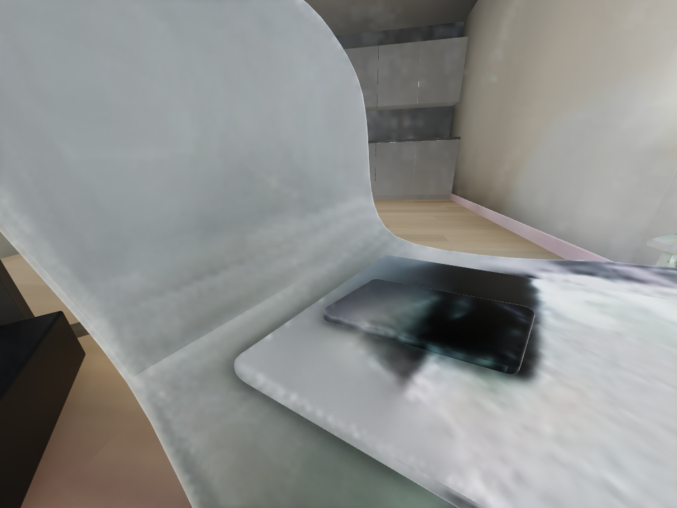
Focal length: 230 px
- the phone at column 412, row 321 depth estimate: 18.3 centimeters
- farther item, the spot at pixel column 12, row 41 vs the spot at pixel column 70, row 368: the spot at pixel column 70, row 368
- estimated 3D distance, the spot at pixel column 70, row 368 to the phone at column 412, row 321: 90.0 centimeters
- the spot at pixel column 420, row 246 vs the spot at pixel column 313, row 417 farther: the spot at pixel column 420, row 246
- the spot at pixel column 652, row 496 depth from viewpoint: 9.3 centimeters
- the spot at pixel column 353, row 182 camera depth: 39.0 centimeters
